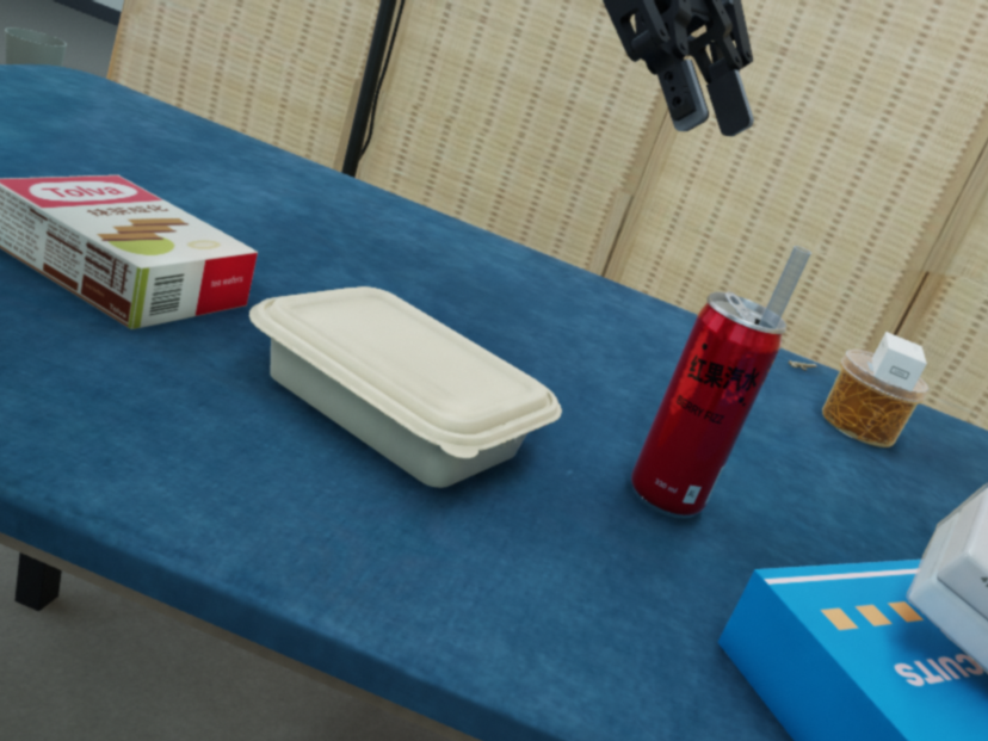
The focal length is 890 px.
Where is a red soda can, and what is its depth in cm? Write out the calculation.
Position in the image: (668, 480)
Edge pixels: (661, 512), (751, 300)
Size in the image = sqrt((751 - 661)^2 + (512 - 300)^2) = 230 px
Real size: about 15.4 cm
Depth = focal length * real size / size in the image = 890 * 15.4 / 230 = 59.6 cm
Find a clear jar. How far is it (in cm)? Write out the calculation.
Position in the image: (875, 424)
Edge pixels: (830, 392), (903, 427)
Size in the image = sqrt((903 - 830)^2 + (427 - 392)^2) = 81 px
Real size: about 7.6 cm
Depth = focal length * real size / size in the image = 890 * 7.6 / 81 = 83.5 cm
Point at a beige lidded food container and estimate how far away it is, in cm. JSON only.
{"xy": [409, 458], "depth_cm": 53.7}
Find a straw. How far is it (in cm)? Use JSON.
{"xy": [770, 312], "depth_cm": 55.6}
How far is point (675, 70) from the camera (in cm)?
53.1
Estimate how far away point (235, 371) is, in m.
0.585
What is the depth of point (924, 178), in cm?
137.1
